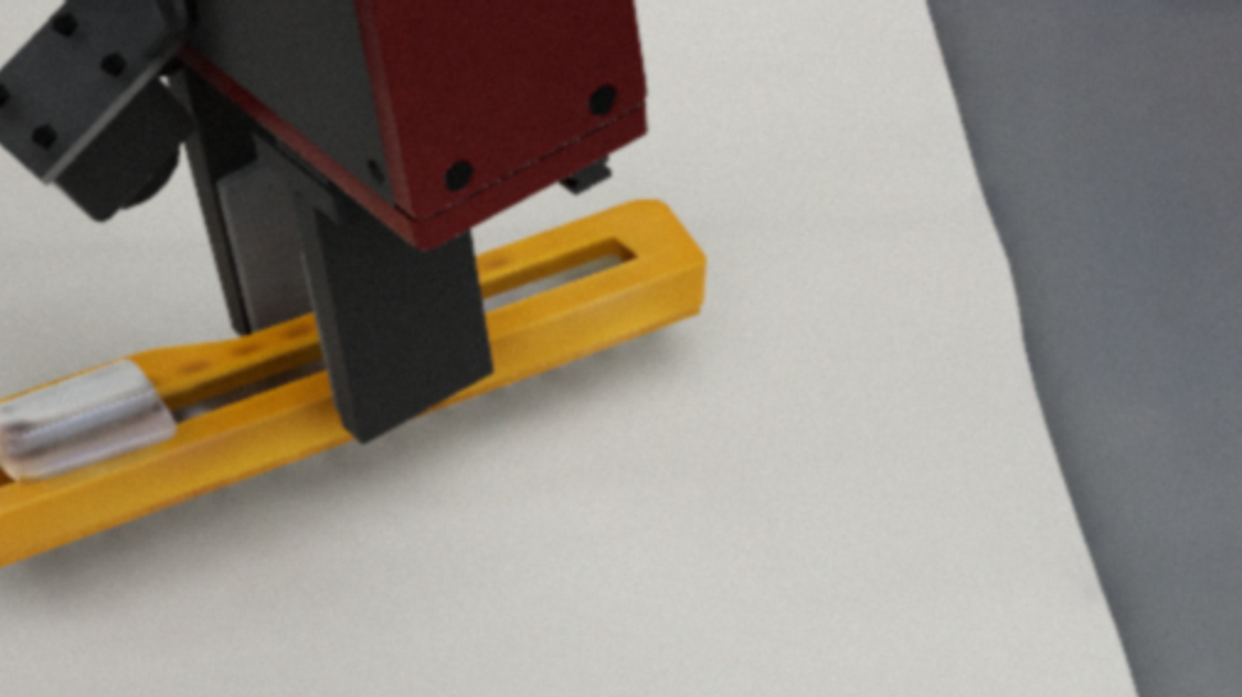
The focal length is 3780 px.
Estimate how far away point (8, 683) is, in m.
0.64
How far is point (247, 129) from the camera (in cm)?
65.9
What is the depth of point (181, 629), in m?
0.65
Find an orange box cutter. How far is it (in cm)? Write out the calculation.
Location: (274, 395)
Endpoints: (95, 367), (145, 514)
Size in the image = sqrt((145 - 95)^2 + (514 - 367)^2) = 155 px
Real size: about 2.7 cm
Depth = focal length * real size / size in the image = 3780 * 2.7 / 155 = 65.8 cm
